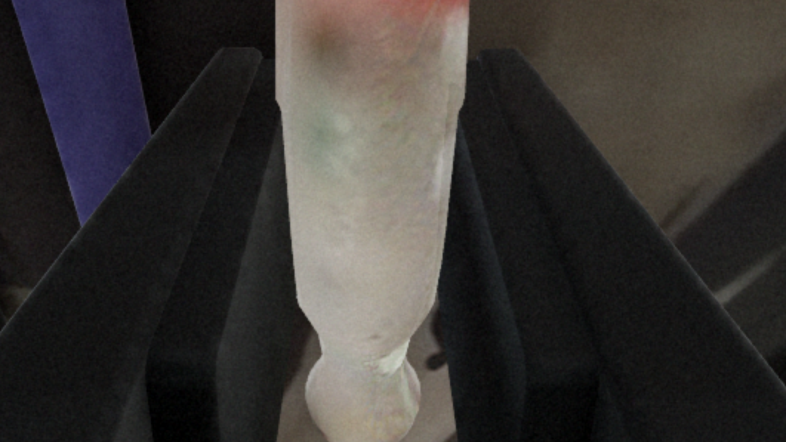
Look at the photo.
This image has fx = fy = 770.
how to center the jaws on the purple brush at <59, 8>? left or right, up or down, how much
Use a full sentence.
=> The in-plane displacement between the gripper axis and the purple brush at <59, 8> amounts to 1.2 inches to the left and 0.5 inches up.
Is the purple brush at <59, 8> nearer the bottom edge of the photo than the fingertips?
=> No.
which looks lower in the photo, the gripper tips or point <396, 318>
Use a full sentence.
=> In the photo, point <396, 318> appears lower than the gripper tips.
